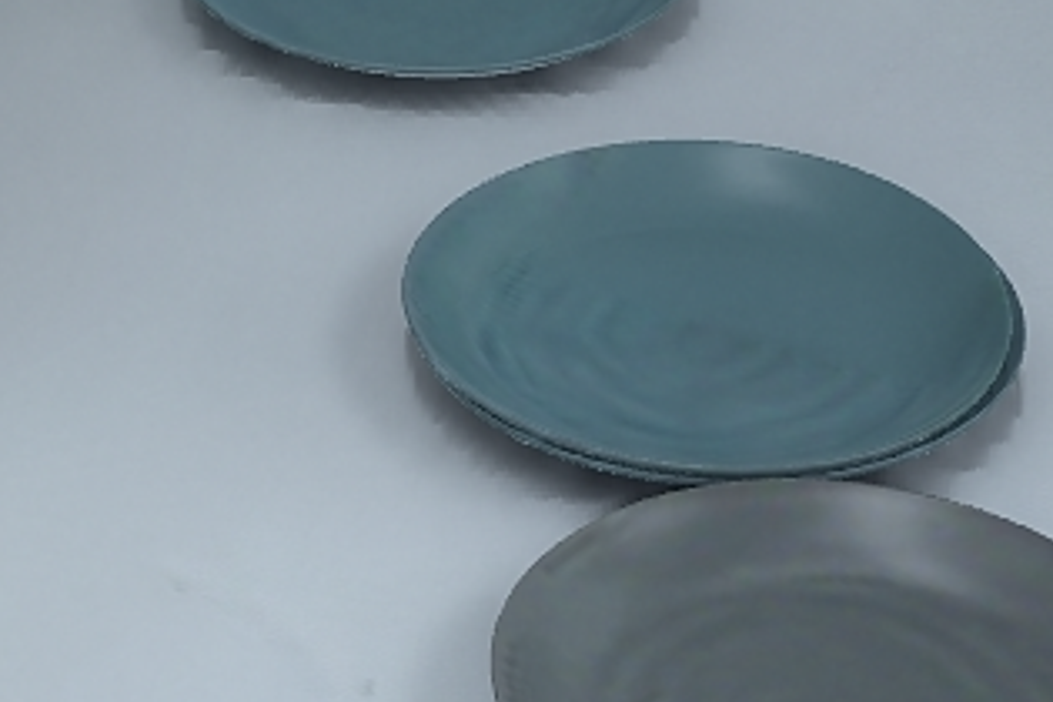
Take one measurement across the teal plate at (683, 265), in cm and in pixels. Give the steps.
Real span ≈ 18.1 cm
Edges: (405, 307), (1008, 307)
Span in the image = 1008 − 405 = 603 px
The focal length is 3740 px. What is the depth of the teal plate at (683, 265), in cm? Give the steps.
Distance = focal length × real span ÷ span in the image = 3740 × 18.1 ÷ 603 = 112.3 cm
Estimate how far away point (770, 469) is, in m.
1.056
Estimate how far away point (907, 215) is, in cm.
116.6
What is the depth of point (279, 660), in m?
1.036
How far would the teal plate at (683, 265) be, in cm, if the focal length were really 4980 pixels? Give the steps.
Distance = focal length × real span ÷ span in the image = 4980 × 18.1 ÷ 603 = 149.5 cm
